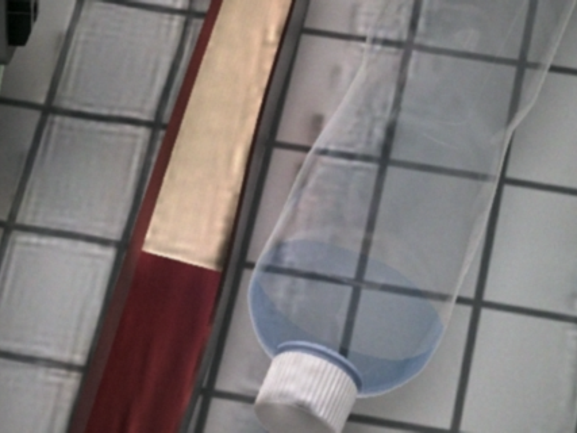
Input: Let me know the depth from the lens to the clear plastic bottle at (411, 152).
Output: ~75.4 centimetres
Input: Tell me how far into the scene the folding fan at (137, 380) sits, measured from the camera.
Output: ~76.6 centimetres
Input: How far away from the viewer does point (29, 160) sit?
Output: ~82.8 centimetres
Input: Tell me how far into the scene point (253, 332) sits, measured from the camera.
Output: ~79.1 centimetres
